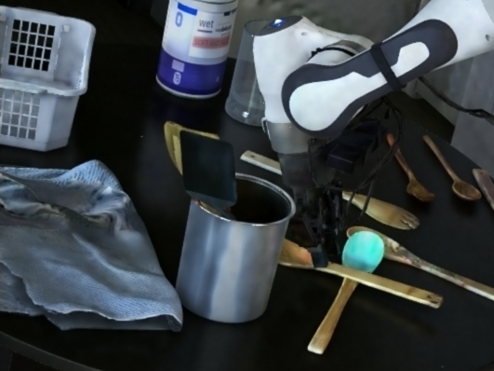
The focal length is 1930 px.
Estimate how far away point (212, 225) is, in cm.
252.8
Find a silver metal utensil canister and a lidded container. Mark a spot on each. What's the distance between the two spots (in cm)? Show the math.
Silver metal utensil canister: at (240, 251), depth ≈ 253.6 cm
Lidded container: at (187, 22), depth ≈ 311.6 cm
Difference across the image ≈ 37.5 cm
Depth difference = 311.6 − 253.6 = 58.0 cm
Total distance = √(difference across the image² + depth difference²) = √(37.5² + 58.0²) = 69.1 cm
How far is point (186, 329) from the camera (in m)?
2.557
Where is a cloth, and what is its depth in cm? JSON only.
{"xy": [65, 257], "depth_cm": 261.8}
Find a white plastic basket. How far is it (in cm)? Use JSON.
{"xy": [34, 102], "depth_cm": 304.3}
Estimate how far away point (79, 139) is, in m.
2.971
